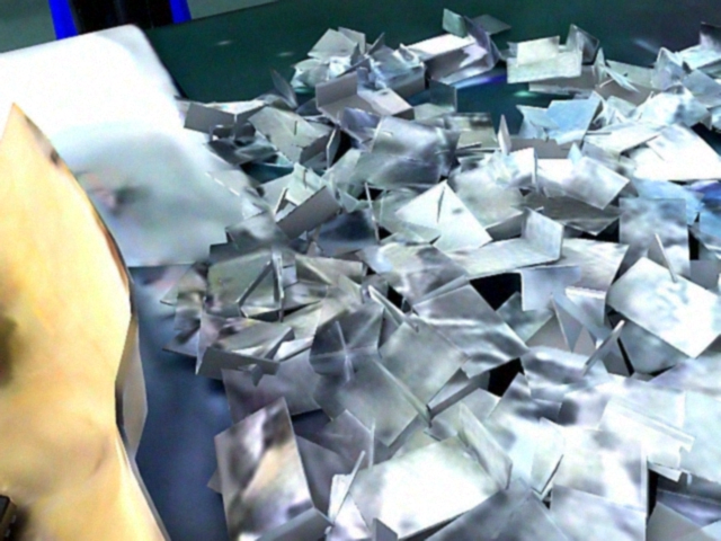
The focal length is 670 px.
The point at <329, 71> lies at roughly 290 millimeters from the camera.
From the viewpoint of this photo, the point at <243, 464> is 150 millimeters away.
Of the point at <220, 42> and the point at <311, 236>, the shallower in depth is the point at <311, 236>.
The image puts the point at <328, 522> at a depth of 140 millimeters.
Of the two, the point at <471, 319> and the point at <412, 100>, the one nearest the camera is the point at <471, 319>.
